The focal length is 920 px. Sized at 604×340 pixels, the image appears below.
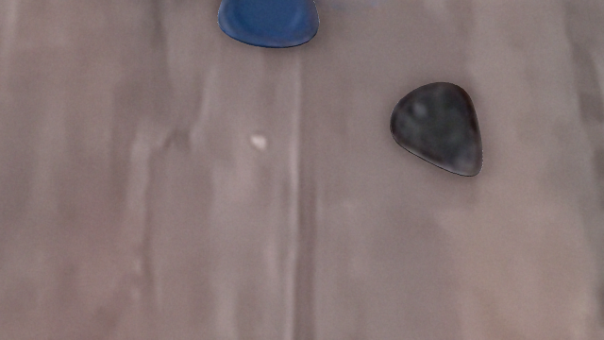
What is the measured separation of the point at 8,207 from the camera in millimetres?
250

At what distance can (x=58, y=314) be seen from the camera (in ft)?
0.788

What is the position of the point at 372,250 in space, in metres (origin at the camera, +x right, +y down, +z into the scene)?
(0.019, 0.022, 0.252)

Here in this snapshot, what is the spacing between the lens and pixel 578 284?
25.3cm

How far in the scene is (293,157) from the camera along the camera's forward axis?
26.0 centimetres

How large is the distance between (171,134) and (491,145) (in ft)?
0.300

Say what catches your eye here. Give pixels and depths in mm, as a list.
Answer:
- black guitar pick [445, 135]: 264 mm

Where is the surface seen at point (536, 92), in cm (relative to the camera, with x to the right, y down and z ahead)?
(6.9, -2.3, 27.3)

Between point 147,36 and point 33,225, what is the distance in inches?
2.54

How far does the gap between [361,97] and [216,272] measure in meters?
0.066

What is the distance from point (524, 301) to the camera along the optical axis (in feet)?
0.820

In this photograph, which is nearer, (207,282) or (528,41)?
(207,282)

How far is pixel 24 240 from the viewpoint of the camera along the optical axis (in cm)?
24.7

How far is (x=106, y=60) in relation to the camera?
0.267 meters

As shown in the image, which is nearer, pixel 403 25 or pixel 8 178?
pixel 8 178

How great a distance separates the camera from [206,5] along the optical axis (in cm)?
27.6

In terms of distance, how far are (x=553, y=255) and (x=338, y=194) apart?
0.202ft
